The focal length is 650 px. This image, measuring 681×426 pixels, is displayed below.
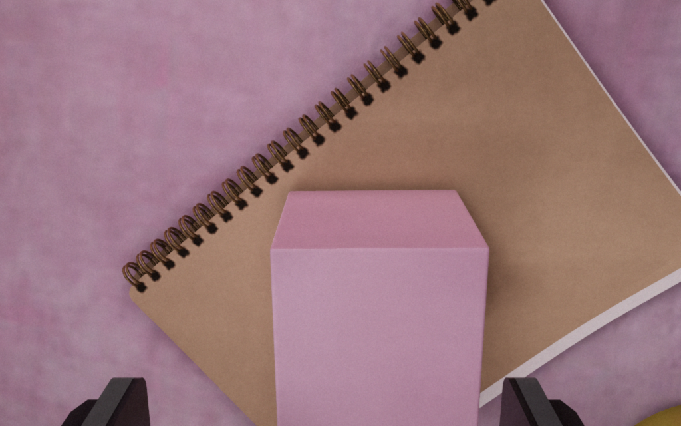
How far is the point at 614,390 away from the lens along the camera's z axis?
0.305 meters

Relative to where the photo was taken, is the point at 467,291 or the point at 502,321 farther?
the point at 502,321

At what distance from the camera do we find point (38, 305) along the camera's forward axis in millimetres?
295

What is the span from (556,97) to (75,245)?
8.40 inches

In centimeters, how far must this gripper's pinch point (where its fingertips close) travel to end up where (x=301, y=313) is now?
4.9

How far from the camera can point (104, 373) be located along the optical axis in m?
0.305

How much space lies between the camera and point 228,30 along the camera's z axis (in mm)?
258

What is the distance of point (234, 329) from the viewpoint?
0.940ft

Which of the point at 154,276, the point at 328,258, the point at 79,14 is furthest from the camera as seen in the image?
the point at 154,276

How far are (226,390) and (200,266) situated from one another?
0.201ft

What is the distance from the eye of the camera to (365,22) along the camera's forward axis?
0.843 feet

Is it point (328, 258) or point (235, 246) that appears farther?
point (235, 246)

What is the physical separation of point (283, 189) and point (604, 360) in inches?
6.66

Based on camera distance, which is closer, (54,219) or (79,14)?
(79,14)

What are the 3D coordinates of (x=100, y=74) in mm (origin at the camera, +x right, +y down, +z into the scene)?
(-98, -56, 264)

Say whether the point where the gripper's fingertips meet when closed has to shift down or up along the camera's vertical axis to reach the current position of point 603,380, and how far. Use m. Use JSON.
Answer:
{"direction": "down", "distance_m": 0.032}

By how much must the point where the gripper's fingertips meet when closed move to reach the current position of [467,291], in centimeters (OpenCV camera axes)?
(4.4, -2.1, 4.3)

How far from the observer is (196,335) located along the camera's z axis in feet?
0.943

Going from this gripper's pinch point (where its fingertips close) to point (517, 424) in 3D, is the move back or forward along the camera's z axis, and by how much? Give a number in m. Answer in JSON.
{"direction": "back", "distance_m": 0.020}

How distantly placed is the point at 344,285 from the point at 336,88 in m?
0.089

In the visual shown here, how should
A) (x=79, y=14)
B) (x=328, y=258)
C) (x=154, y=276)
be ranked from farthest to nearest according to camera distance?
1. (x=154, y=276)
2. (x=79, y=14)
3. (x=328, y=258)

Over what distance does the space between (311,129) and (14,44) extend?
12.5 centimetres

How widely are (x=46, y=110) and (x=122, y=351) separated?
4.49 inches

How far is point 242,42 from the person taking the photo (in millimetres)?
260

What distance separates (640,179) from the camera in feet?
0.856

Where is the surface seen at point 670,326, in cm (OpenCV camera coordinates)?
(15.1, 5.2, 29.5)

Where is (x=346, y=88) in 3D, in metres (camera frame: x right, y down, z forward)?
(0.002, -0.051, 0.265)
